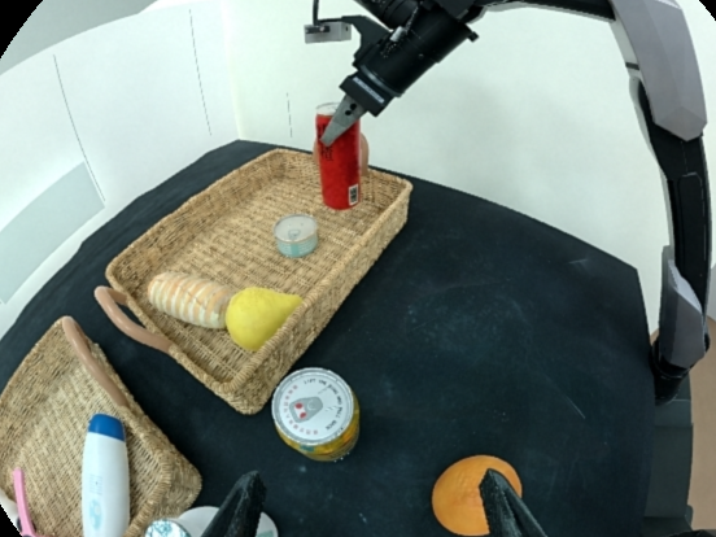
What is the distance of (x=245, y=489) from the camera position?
84mm

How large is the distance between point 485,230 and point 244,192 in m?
0.424

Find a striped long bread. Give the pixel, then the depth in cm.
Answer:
[214, 301], 29.7 cm

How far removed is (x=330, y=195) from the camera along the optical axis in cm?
38.3

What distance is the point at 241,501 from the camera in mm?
78

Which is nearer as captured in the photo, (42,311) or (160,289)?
(160,289)

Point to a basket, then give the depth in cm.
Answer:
[234, 261], 39.6 cm

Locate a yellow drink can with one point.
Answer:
[324, 426]

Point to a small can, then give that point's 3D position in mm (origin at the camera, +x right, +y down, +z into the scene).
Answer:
[297,245], at (-79, -30, 385)

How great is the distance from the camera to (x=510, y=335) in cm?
32.2

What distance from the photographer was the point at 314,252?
1.351 ft

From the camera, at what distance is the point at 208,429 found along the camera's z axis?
243mm

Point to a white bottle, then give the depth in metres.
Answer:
(104, 455), 0.168 metres

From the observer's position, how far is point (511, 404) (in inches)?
10.30

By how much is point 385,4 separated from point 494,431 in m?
0.436

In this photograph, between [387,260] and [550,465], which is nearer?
[550,465]

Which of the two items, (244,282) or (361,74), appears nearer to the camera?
(361,74)

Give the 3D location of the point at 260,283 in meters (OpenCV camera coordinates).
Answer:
(-0.126, 0.019, 0.370)

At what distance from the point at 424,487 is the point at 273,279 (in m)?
0.295

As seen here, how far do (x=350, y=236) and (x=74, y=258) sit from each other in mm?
583

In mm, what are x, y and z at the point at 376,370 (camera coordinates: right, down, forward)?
(19, 106, 296)

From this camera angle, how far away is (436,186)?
0.555 meters
